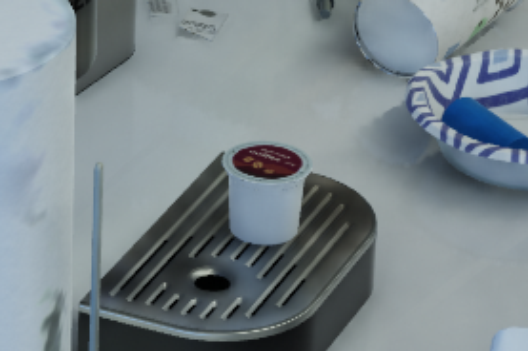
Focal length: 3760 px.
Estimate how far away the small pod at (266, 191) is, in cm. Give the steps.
Real size ≈ 5.9 cm
Opposite edges: (266, 141), (266, 243)
Apparent size = 243 - 141 = 102 px
Depth = focal length * real size / apparent size = 3760 * 5.9 / 102 = 217.5 cm
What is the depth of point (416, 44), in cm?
236.5
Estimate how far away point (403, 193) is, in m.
2.25
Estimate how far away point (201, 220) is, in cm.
212.6
